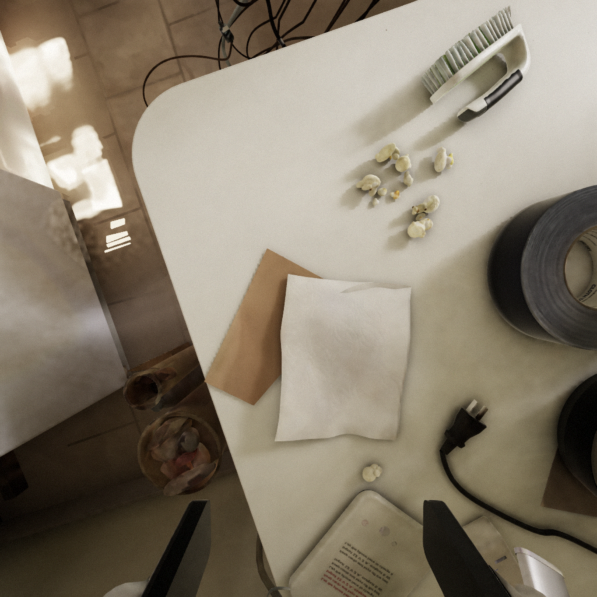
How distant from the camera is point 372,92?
0.285 m

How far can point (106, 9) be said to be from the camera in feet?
3.292

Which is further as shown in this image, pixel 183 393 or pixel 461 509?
pixel 183 393

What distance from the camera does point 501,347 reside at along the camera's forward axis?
0.298 meters

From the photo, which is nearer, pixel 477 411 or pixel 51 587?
pixel 477 411

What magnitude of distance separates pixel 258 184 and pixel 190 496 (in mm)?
1052

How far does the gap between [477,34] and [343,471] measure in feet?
1.516

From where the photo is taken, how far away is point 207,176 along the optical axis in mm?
293

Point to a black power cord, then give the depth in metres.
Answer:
(467,424), 0.283 metres

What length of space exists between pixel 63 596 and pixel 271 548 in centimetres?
81.6

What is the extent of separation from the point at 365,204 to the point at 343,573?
0.414 meters

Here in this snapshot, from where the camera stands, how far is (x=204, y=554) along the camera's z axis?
0.095 m

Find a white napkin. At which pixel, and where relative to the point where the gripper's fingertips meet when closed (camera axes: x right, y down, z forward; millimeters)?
[340,388], offset (40, 15, 184)

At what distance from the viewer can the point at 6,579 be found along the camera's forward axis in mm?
802

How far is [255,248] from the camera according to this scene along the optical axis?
29.6 cm

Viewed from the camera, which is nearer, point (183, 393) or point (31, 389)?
point (31, 389)

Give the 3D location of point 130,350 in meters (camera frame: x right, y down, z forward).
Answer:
(-0.674, 0.209, 1.071)

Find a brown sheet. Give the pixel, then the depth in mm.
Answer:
(260, 323), 298 mm

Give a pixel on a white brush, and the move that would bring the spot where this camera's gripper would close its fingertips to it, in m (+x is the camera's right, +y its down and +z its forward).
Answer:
(513,46), offset (0.206, -0.334, 0.151)

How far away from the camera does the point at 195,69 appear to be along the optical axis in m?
1.010

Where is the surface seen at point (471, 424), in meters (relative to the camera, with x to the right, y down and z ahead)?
(0.183, 0.133, 0.282)
